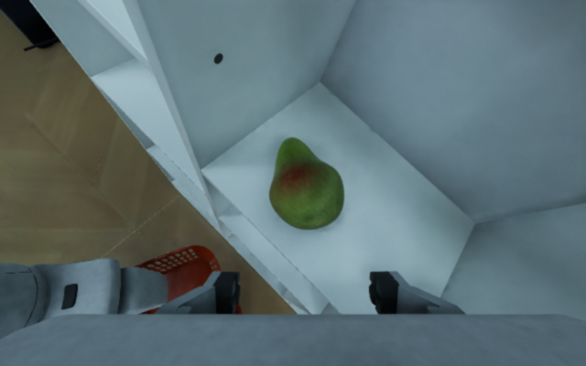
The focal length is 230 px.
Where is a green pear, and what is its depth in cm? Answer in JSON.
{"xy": [313, 189], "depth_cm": 17.3}
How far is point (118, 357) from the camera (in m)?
0.063
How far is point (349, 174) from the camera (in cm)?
26.2
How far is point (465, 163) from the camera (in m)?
0.260
